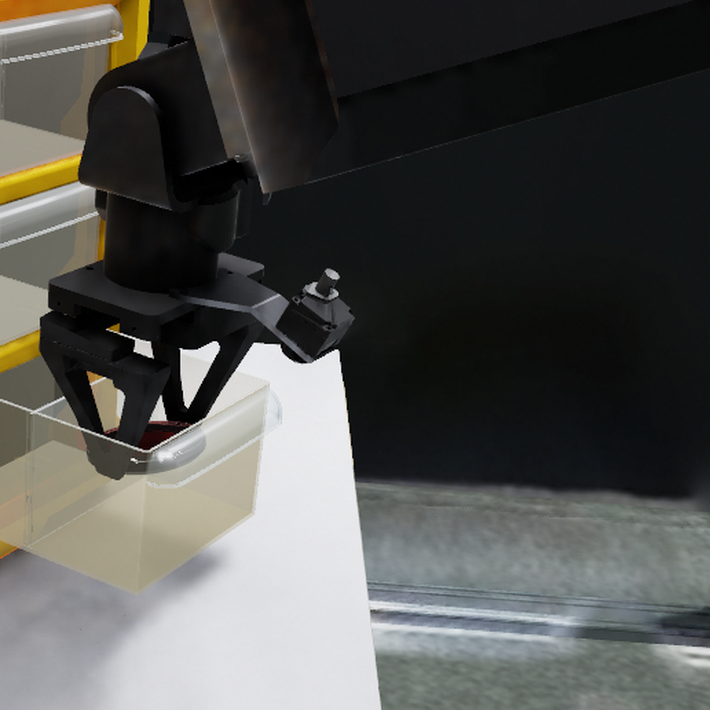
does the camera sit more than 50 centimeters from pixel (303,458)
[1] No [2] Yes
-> 2
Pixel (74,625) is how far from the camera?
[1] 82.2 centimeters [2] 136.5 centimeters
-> 1
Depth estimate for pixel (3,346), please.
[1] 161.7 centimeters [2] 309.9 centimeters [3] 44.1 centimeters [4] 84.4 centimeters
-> 4
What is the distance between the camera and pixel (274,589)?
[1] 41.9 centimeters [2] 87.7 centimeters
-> 2
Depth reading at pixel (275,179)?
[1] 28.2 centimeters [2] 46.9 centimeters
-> 2
